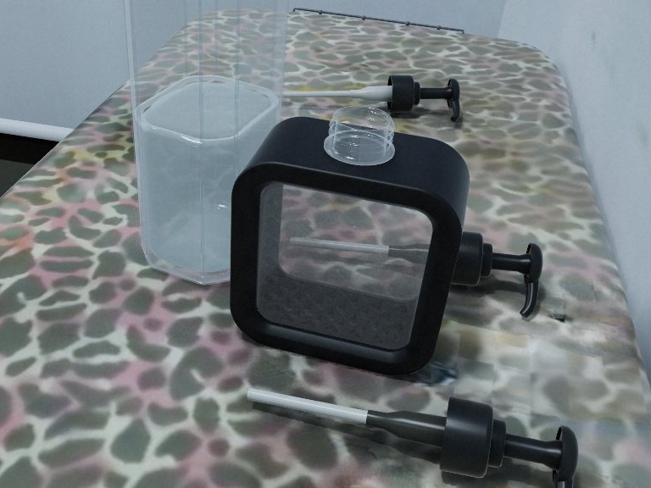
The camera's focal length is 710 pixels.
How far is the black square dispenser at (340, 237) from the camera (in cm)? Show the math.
Physical span: about 12.4 cm
Edges: (312, 357), (372, 107)
Apparent span = sqrt((372 - 312)^2 + (357 - 107)^2) = 257 px
Depth = focal length * physical span / apparent span = 710 * 12.4 / 257 = 34.3 cm
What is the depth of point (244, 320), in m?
0.355
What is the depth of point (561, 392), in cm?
34.7
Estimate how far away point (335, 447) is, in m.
0.312
